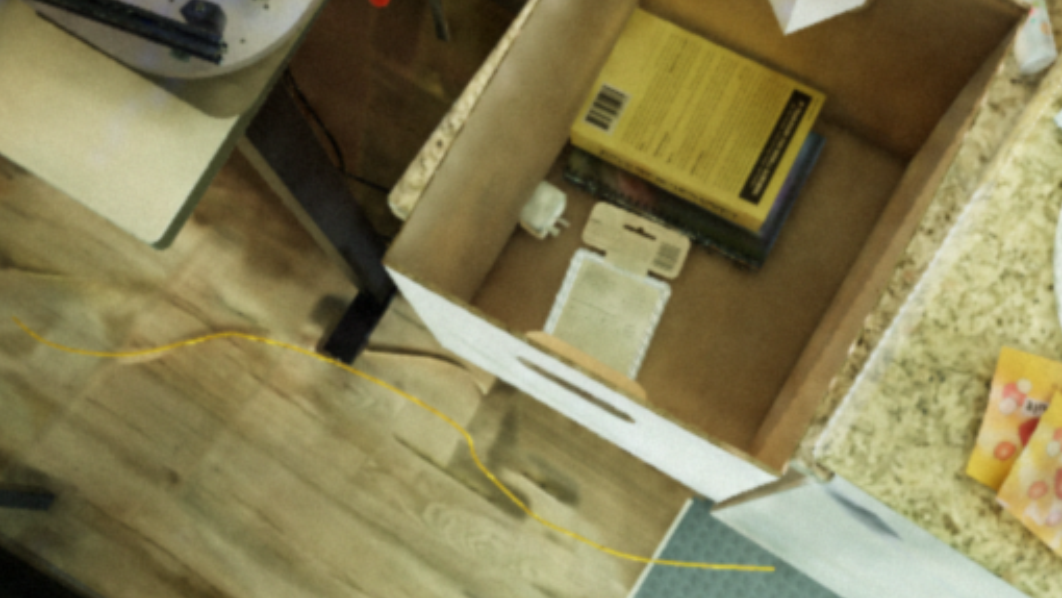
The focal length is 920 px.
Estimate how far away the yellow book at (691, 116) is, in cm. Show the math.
Real size ≈ 20.0 cm
Opposite edges: (602, 73), (791, 164)
Apparent size = √((791 − 602)² + (164 − 73)²) = 210 px
Depth = focal length × real size ÷ apparent size = 920 × 20.0 ÷ 210 = 87.6 cm
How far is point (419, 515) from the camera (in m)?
1.721
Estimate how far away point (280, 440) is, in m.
1.742
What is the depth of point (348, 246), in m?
1.421
